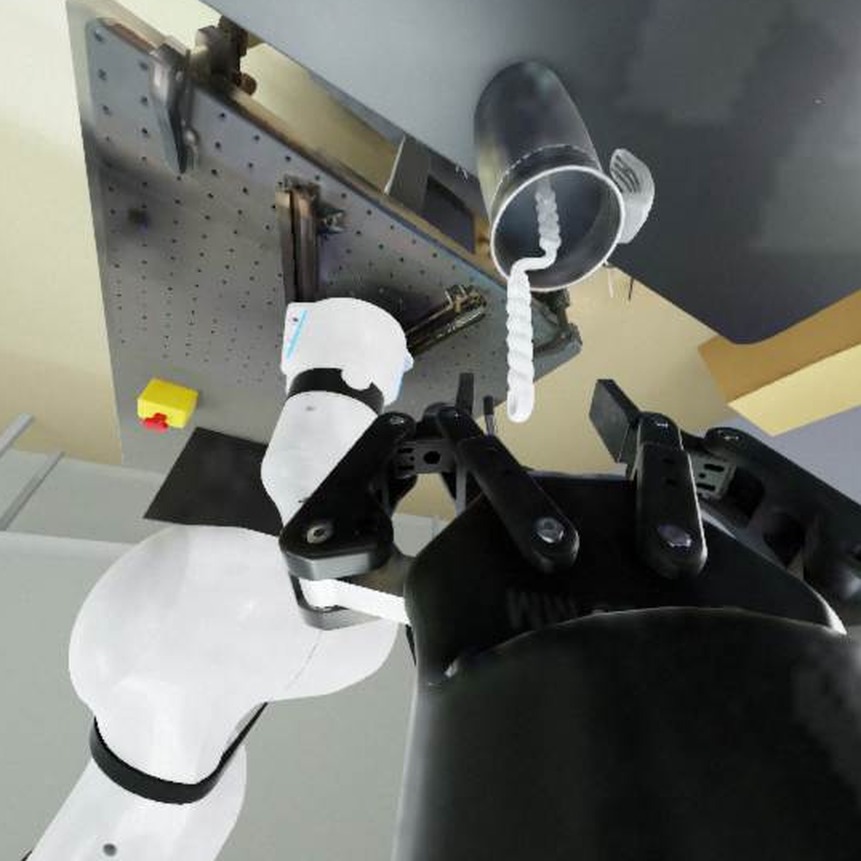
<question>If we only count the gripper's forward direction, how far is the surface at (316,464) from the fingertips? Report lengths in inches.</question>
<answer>3.7 inches</answer>
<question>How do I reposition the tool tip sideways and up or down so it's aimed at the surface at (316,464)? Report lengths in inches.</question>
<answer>6.9 inches left; 5.1 inches down</answer>
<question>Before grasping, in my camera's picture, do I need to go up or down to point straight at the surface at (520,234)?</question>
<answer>up</answer>
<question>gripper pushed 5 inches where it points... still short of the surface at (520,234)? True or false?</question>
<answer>true</answer>
